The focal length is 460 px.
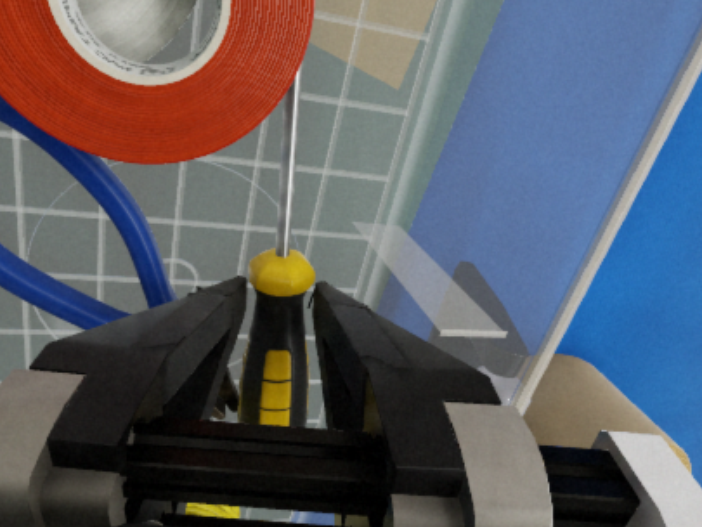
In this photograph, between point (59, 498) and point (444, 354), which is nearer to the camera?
point (59, 498)

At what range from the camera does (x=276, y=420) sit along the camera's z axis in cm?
17.0

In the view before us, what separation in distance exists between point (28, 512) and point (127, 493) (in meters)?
0.017

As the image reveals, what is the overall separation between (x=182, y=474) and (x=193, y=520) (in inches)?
1.16

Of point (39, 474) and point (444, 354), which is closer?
point (39, 474)

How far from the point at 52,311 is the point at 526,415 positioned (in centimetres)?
19.4

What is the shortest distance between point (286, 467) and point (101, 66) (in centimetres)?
8.6

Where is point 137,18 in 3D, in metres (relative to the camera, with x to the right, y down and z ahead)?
(-0.051, -0.059, 0.100)

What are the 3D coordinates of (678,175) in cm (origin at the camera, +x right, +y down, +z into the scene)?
(13.7, -3.9, 21.2)

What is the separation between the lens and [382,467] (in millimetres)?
86

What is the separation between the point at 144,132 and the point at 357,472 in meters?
0.081

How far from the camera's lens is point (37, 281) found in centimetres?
13.5

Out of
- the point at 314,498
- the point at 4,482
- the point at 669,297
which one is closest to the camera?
the point at 4,482

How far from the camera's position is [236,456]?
0.082 metres

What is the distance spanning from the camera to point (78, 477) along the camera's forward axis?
0.071 m

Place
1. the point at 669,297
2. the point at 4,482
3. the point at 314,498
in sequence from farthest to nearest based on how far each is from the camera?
the point at 669,297 > the point at 314,498 > the point at 4,482

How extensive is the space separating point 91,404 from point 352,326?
6.1cm

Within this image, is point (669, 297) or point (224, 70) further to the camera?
point (669, 297)

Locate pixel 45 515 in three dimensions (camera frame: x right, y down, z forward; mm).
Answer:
(-48, 39, 71)

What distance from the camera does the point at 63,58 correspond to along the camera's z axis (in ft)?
0.276

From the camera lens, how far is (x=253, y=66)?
0.098 m

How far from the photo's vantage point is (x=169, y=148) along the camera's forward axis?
0.101 meters

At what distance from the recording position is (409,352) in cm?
10.3
